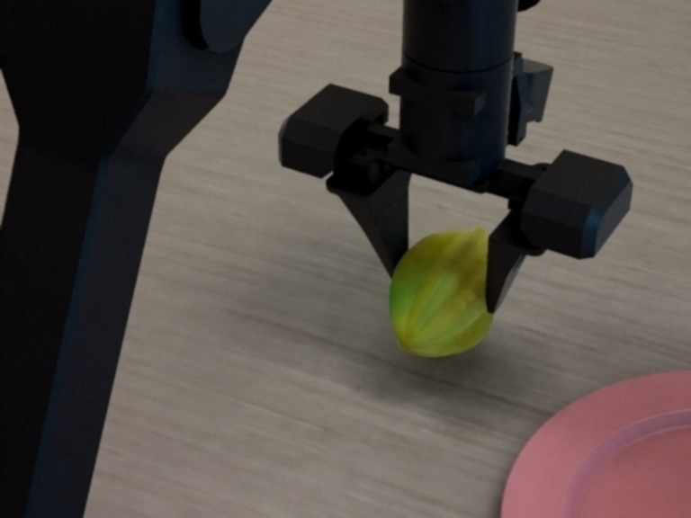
Input: Which is farther out, the spot at pixel (230, 246) or the spot at pixel (464, 415)?
Output: the spot at pixel (230, 246)
Input: Which is farther out, the spot at pixel (544, 138) or the starfruit at (431, 293)?
Output: the spot at pixel (544, 138)
Input: Which is farther out, the spot at pixel (365, 95) or the spot at pixel (108, 352)?
Output: the spot at pixel (365, 95)
Input: Which is farther out, the spot at pixel (648, 313) or the spot at pixel (471, 5)?
Output: the spot at pixel (648, 313)
Input: What's the length of the vector from the starfruit at (431, 293) to the spot at pixel (471, 5)?
Output: approximately 171 millimetres
